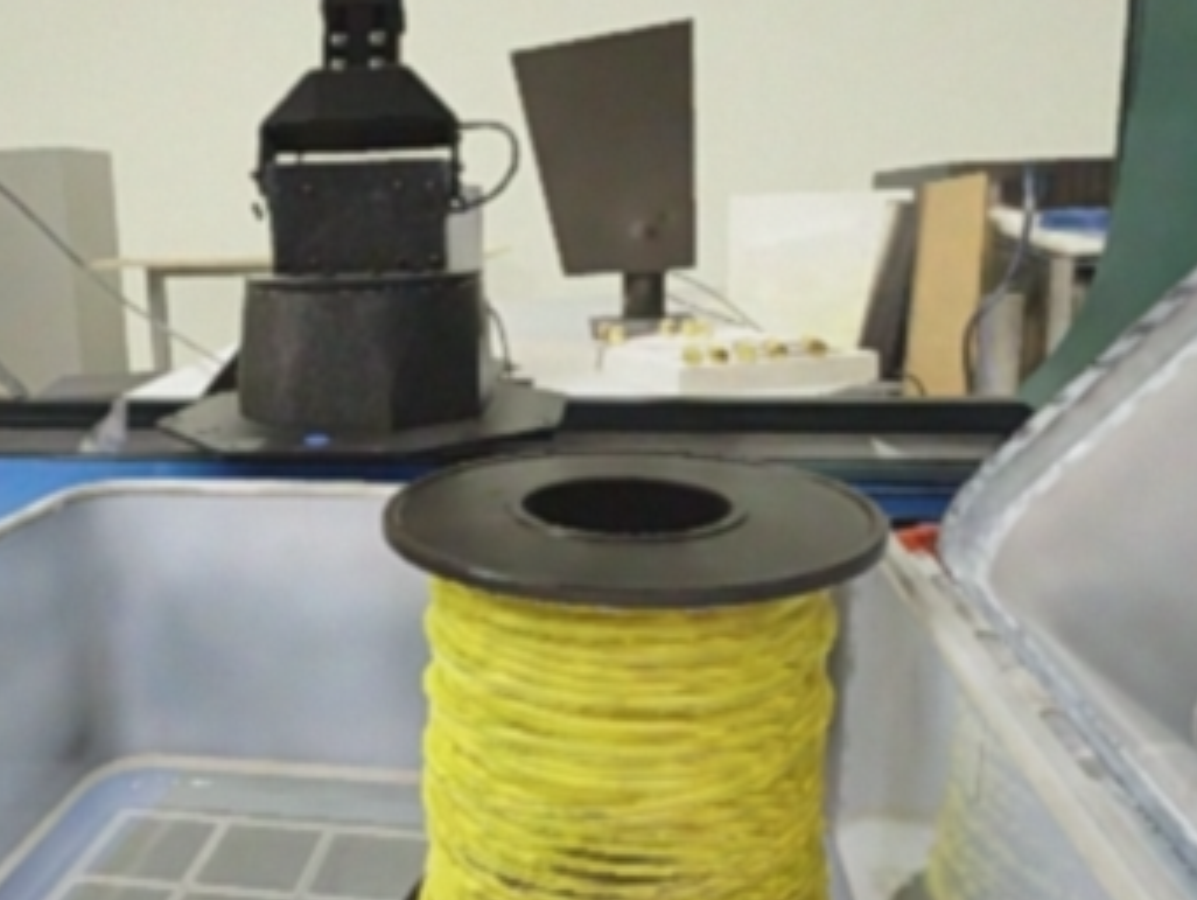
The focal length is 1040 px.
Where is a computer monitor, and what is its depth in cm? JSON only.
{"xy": [589, 110], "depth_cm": 129.6}
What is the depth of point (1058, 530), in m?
0.207
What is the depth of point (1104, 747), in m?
0.127
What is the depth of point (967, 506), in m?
0.207
